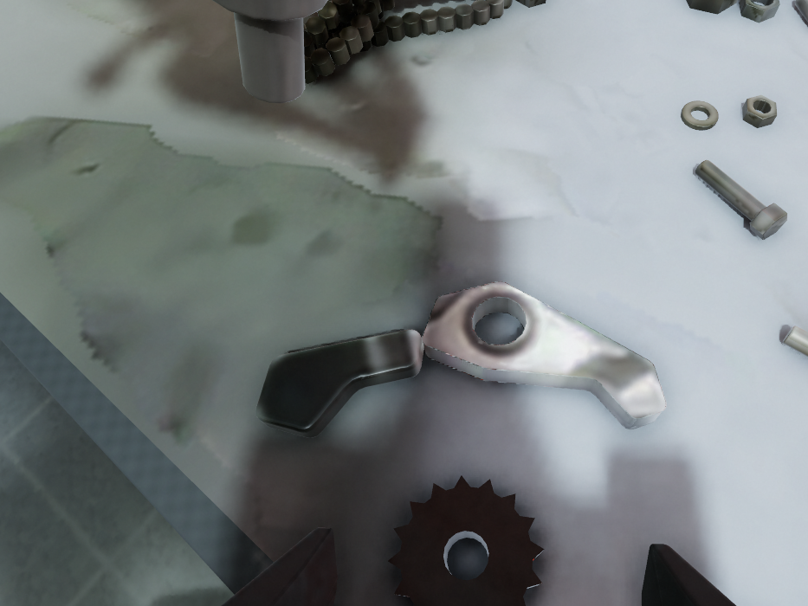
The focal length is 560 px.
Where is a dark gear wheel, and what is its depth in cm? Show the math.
Position in the image: (480, 514)
Edge pixels: (400, 549), (534, 571)
Size in the image = √((534 − 400)² + (571 − 549)²) = 136 px
Real size ≈ 2.7 cm
Depth = focal length × real size ÷ size in the image = 560 × 2.7 ÷ 136 = 11.1 cm
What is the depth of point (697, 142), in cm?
18.2
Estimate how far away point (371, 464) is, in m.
0.136
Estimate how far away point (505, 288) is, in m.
0.148
